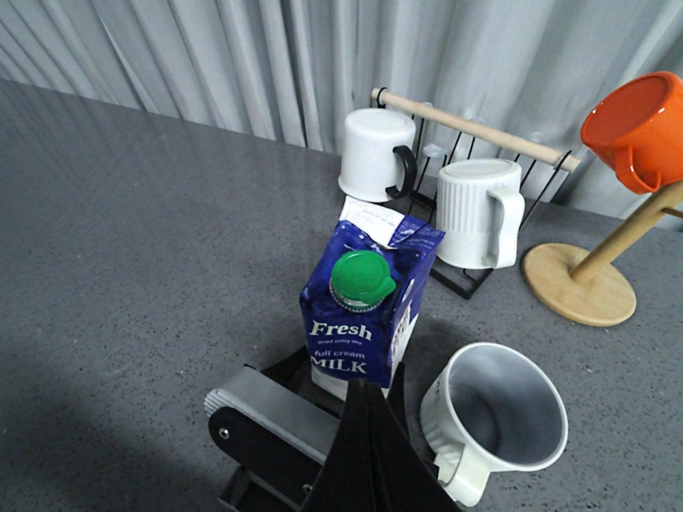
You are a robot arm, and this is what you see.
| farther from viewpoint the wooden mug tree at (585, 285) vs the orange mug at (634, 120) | The wooden mug tree. |
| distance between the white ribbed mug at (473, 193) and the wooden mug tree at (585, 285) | 24 cm. |
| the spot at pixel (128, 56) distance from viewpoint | 63 cm. |
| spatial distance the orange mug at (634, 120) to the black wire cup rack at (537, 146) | 6 cm. |
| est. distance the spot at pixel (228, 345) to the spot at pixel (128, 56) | 73 cm. |
